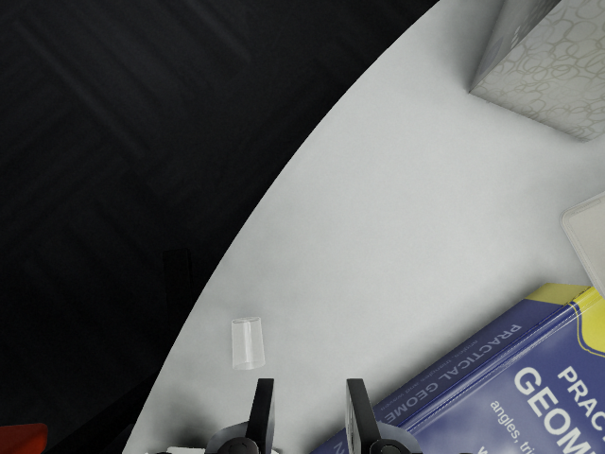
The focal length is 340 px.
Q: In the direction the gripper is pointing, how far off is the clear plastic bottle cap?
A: Approximately 0.105 metres
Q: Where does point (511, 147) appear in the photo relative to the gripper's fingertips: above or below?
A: Above
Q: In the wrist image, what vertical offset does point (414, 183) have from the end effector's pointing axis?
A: Up: 0.096 metres
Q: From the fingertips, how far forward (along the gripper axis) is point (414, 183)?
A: Approximately 0.155 metres
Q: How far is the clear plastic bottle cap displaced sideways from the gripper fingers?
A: Left: 0.046 metres
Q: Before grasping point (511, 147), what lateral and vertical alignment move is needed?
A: Right: 0.178 metres / up: 0.128 metres
